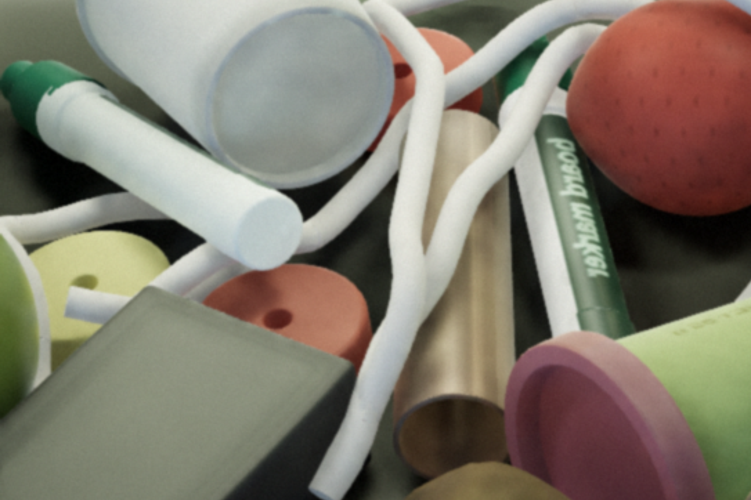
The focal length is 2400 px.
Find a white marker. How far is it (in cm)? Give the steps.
Position in the image: (130, 144)
Endpoints: (150, 204), (188, 142)
Apparent span = √((188 − 150)² + (204 − 142)²) = 73 px
True span ≈ 1.5 cm
Depth = focal length × true span / apparent span = 2400 × 1.5 / 73 = 49.3 cm
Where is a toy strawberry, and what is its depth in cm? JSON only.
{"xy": [685, 71], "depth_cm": 48.0}
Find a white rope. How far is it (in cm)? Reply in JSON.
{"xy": [411, 274], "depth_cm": 44.3}
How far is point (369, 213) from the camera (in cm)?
52.4
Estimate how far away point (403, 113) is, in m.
0.522
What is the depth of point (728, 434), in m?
0.404
